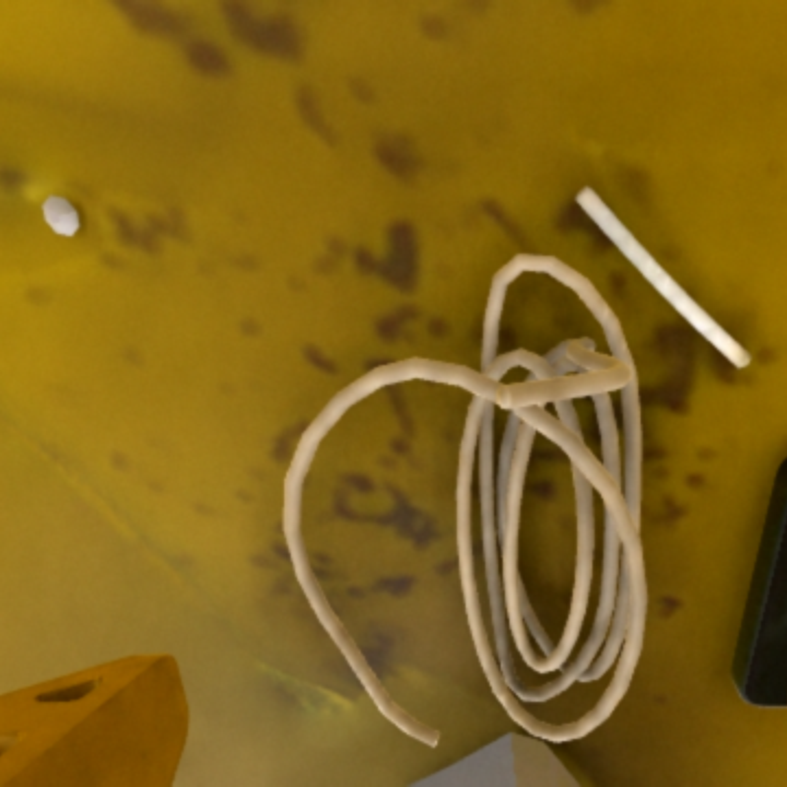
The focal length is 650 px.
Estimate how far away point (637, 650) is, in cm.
11.5
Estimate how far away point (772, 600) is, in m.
0.146
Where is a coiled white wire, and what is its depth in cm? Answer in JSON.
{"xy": [617, 366], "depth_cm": 9.0}
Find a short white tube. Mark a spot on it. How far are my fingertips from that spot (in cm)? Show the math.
Where the fingertips would meet: at (487, 678), depth ≈ 9.1 cm
Short white tube: at (635, 254), depth ≈ 12.2 cm
Ahead = object depth − fingertip depth = 12.2 − 9.1 = 3.1 cm
Right of the fingertips ≈ 2.9 cm
Down from the fingertips ≈ -6.6 cm
Distance = √(ahead² + right² + down²) = √(3.1² + 2.9² + (-6.6)²) = 7.8 cm
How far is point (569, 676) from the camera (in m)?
0.143
